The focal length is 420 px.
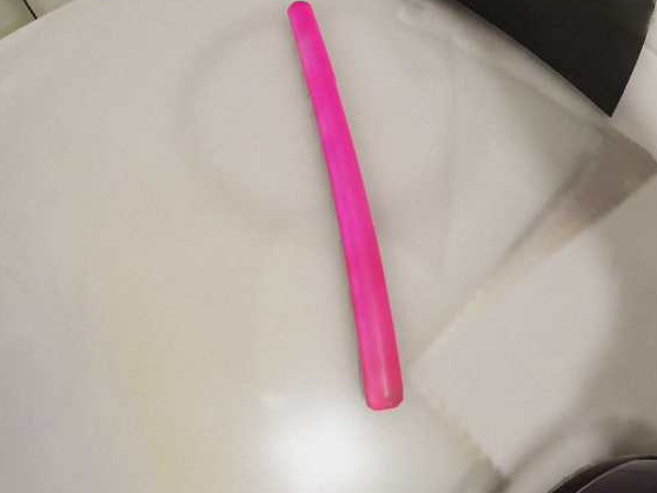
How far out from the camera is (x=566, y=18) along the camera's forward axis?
137mm

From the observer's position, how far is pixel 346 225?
10.1 cm

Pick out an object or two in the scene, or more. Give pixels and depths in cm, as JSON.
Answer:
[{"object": "black sheet", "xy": [585, 0], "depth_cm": 14.2}, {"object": "pink pen", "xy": [360, 271], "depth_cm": 9.6}]

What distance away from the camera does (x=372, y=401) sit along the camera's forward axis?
0.09 metres

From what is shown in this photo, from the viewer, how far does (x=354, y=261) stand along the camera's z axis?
98 millimetres

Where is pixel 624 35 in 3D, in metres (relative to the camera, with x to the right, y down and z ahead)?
(0.134, -0.080, 0.135)

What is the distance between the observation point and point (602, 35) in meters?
0.13

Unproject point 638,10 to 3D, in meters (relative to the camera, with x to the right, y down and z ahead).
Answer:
(0.157, -0.099, 0.141)

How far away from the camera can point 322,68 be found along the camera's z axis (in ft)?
0.39

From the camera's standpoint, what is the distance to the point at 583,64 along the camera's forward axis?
0.422 feet

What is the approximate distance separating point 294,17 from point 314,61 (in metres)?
0.03

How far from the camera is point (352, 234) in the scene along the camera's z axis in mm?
100
